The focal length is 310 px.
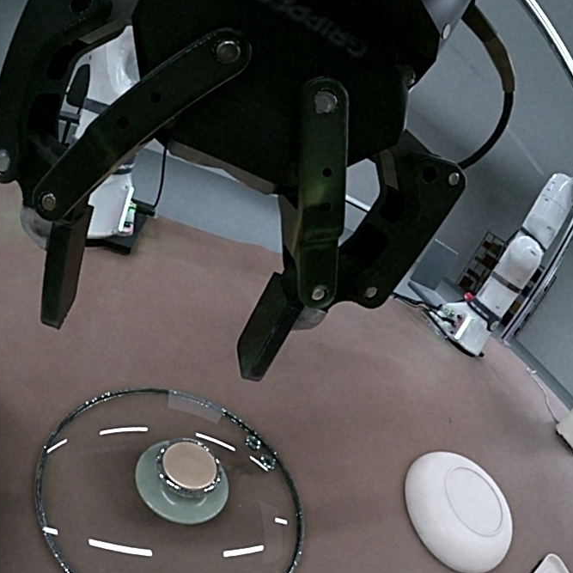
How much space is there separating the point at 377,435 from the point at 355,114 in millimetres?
401

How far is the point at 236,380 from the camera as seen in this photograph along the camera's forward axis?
36.0 centimetres

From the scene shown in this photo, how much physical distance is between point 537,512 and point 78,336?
732mm

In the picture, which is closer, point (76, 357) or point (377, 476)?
point (76, 357)

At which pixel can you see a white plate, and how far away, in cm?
(439, 515), 25.0 cm

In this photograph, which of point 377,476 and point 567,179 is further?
point 567,179

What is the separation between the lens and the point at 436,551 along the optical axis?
22.1 cm

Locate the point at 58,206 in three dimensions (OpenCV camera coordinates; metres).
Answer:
(-0.059, -0.020, 0.065)

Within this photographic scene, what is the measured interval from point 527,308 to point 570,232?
17.49 inches

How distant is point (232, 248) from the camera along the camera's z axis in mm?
714

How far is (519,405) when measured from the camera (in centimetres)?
67.6

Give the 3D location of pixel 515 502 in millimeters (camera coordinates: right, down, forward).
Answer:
(365, 353, 326)

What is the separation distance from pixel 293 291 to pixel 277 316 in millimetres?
10

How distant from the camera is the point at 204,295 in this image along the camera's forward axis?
48.7 centimetres

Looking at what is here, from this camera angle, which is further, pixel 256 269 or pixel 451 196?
pixel 256 269

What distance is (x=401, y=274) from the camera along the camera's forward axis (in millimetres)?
102

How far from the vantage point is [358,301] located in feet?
0.342

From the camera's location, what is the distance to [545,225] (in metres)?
0.672

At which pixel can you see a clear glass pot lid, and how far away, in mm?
(135,483), 171 mm
